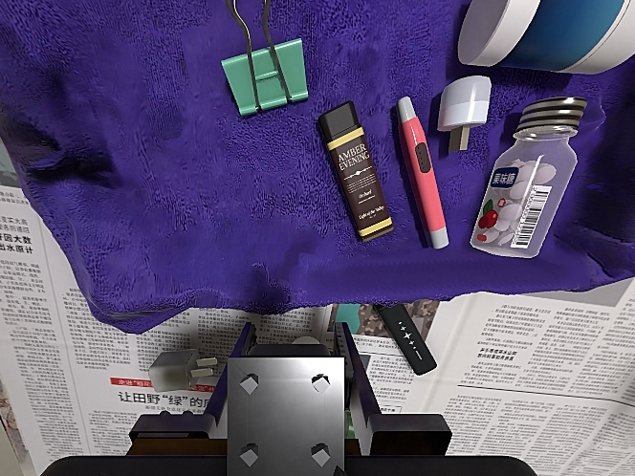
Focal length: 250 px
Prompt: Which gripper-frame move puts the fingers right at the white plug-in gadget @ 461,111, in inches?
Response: 3.5 in right, then 4.9 in up, then 1.3 in forward.

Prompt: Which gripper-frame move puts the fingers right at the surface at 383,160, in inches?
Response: 2.2 in right, then 4.0 in up, then 2.1 in forward.

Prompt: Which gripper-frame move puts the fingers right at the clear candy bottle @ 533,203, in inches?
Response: 5.4 in right, then 3.0 in up, then 1.0 in forward.

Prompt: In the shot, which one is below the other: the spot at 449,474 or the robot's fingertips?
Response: The spot at 449,474.

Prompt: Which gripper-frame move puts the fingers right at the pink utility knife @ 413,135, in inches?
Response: 2.7 in right, then 4.5 in up, then 1.5 in forward.

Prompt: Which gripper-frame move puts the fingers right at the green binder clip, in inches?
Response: 0.4 in left, then 5.5 in up, then 1.6 in forward.

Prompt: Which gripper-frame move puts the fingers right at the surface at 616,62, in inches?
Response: 6.4 in right, then 5.7 in up, then 1.4 in forward.

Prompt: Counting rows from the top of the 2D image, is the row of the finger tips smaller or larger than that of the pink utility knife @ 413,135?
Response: Larger.

